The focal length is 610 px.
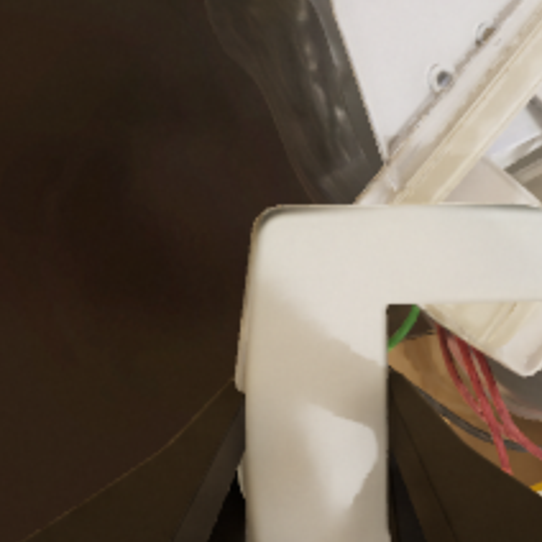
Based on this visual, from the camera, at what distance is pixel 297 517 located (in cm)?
10.2

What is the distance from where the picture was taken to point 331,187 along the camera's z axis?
0.20 metres

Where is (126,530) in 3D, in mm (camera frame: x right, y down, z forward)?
(-15, 28, 60)

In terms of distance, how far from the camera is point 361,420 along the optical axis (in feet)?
0.34

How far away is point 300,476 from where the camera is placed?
103 millimetres

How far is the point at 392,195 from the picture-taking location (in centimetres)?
18.1

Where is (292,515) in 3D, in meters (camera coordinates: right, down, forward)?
(0.003, 0.043, 0.102)

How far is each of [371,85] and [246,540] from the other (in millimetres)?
126

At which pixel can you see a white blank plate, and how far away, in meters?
(394, 39), 0.165 meters

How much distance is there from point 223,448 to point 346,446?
2.9 centimetres

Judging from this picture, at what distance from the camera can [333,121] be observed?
0.19 metres

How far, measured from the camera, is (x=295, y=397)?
4.05 inches

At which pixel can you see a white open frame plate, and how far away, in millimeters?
(387,254), 107 millimeters

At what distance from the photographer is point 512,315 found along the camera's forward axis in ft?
0.60

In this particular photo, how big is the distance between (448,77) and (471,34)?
1.6 cm
